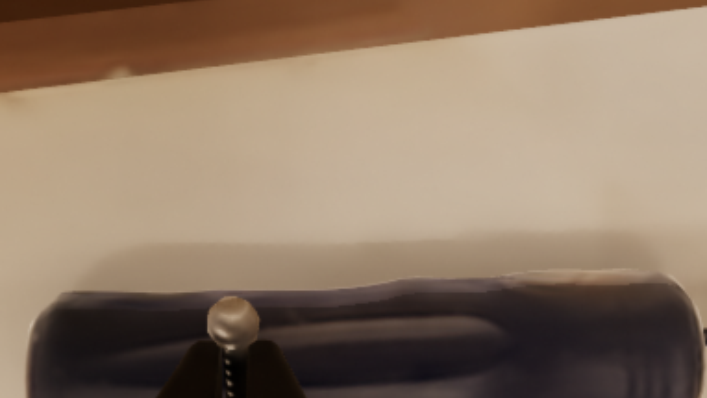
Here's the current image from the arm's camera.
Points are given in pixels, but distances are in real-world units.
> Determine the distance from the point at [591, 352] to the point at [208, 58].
0.074 meters.
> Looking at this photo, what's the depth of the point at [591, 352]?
0.203 meters.
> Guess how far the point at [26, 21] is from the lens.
0.195 meters.
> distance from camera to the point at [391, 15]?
0.196 meters.
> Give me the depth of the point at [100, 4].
0.196 meters.
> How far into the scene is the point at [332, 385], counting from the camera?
0.200 meters.
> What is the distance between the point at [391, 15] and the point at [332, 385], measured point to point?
0.057 meters.
